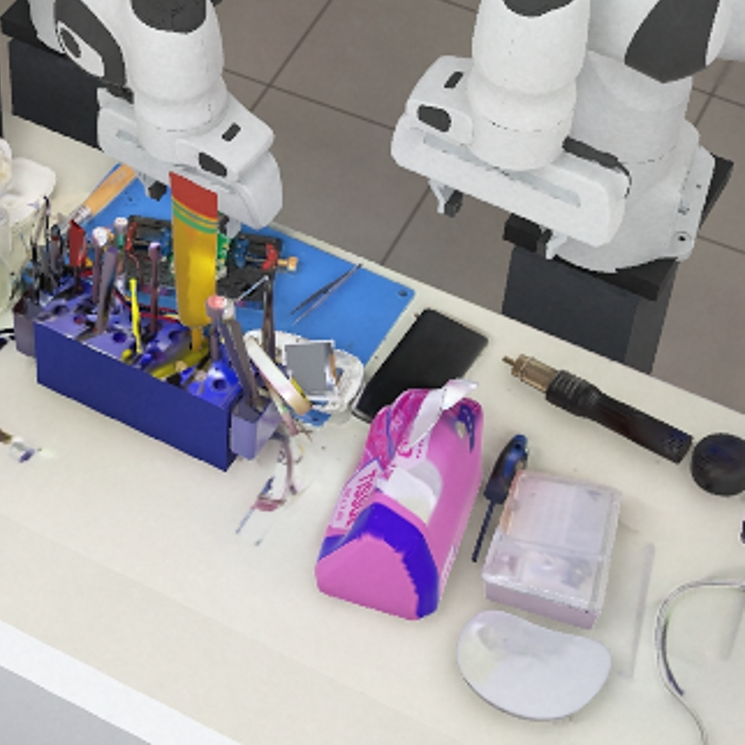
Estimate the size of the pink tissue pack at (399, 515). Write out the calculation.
Actual size ≈ 21.2 cm
Edges: (368, 608), (444, 386)
Apparent size = √((444 - 368)² + (608 - 386)²) = 235 px
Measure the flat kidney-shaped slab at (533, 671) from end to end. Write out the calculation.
Actual size ≈ 12.7 cm
Edges: (455, 648), (597, 691)
Apparent size = √((597 - 455)² + (691 - 648)²) = 148 px
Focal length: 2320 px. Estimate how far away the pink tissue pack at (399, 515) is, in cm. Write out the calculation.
Depth = focal length · actual size / apparent size = 2320 · 21.2 / 235 = 209.3 cm
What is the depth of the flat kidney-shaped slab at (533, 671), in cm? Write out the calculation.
Depth = focal length · actual size / apparent size = 2320 · 12.7 / 148 = 199.1 cm
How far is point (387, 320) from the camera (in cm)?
232.4
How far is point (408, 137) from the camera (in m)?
1.94
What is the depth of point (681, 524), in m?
2.16
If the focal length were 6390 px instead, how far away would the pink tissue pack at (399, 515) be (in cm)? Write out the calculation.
Depth = focal length · actual size / apparent size = 6390 · 21.2 / 235 = 576.5 cm
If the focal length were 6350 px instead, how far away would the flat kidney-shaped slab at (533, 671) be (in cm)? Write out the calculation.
Depth = focal length · actual size / apparent size = 6350 · 12.7 / 148 = 544.9 cm
